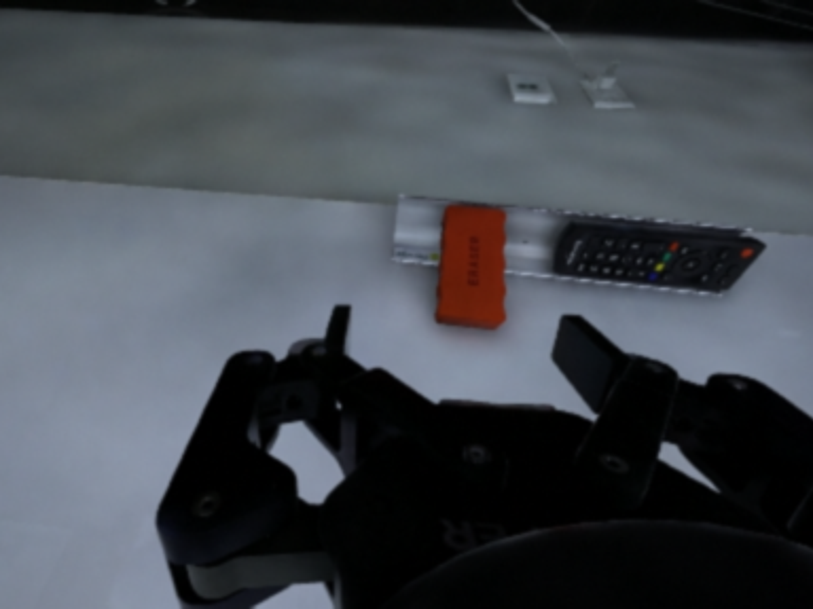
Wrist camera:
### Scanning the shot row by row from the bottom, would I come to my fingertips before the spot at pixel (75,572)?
nope

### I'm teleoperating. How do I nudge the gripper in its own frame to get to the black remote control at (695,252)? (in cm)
right 24.5 centimetres, down 1.6 centimetres, forward 17.6 centimetres

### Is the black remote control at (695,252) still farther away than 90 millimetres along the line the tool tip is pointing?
yep

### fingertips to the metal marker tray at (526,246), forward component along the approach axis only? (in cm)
22.2 centimetres

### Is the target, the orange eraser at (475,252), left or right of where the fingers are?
right

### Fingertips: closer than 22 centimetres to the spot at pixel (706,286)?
nope

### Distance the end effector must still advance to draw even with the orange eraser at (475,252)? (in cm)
16.8 centimetres

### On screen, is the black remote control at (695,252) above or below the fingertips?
above

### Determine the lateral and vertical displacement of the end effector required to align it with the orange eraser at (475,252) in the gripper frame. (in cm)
right 5.5 centimetres, down 1.7 centimetres

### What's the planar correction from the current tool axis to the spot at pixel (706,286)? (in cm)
right 27.4 centimetres, down 5.1 centimetres

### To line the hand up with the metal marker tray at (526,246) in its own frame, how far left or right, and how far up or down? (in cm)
right 11.9 centimetres, down 2.4 centimetres

